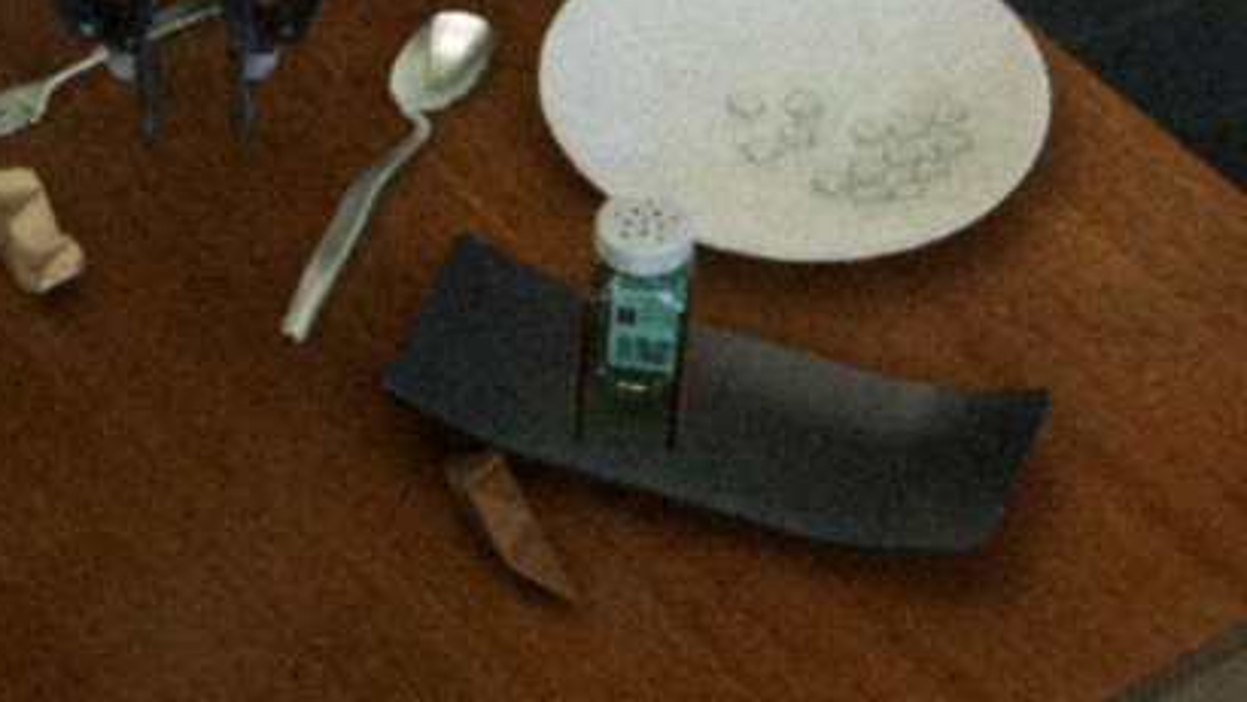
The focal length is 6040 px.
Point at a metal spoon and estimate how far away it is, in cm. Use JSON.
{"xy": [433, 77], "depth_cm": 262.2}
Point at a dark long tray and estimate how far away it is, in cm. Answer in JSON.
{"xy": [865, 490], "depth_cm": 242.9}
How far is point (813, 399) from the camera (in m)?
2.46
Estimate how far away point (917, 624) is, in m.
2.39
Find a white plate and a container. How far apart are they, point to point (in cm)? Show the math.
White plate: at (652, 117), depth ≈ 259.3 cm
Container: at (646, 338), depth ≈ 240.1 cm
Offset across the image ≈ 8.9 cm
Depth offset = 259.3 − 240.1 = 19.2 cm
Straight-line distance = √(offset across the image² + depth offset²) = √(8.9² + 19.2²) = 21.2 cm
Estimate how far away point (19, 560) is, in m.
2.40
